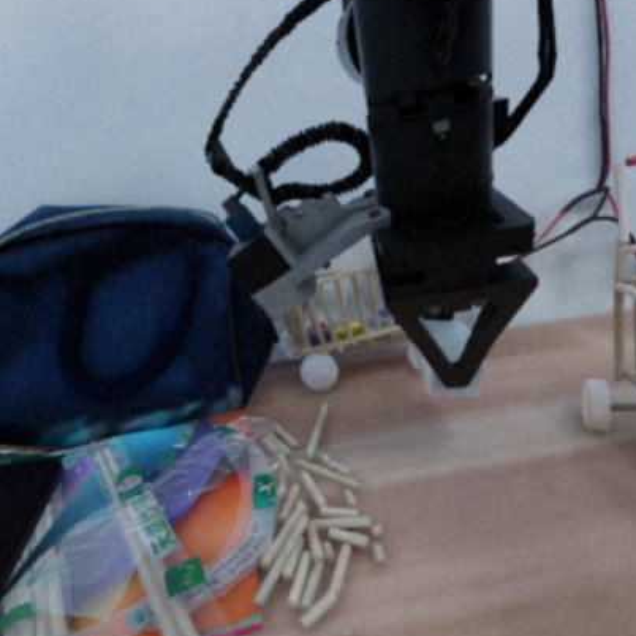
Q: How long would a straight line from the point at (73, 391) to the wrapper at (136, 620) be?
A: 7 in.
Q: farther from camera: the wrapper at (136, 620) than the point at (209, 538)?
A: No.
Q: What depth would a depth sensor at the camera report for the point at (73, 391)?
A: 12 in.
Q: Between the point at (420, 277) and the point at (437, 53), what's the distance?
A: 4 in.
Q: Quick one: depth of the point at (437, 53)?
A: 7 in.
